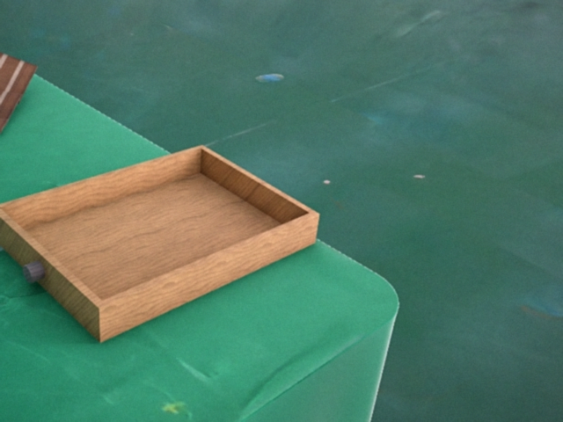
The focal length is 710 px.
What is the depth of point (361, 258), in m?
2.019
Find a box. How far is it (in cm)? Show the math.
Pixel: (179, 236)
Endpoints: (26, 280), (297, 201)
Apparent span = √((297 - 26)² + (280 - 201)²) = 282 px
Actual span ≈ 30.5 cm
Depth = focal length × actual span / apparent span = 710 × 30.5 / 282 = 76.8 cm
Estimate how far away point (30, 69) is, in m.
1.072
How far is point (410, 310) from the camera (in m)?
1.830
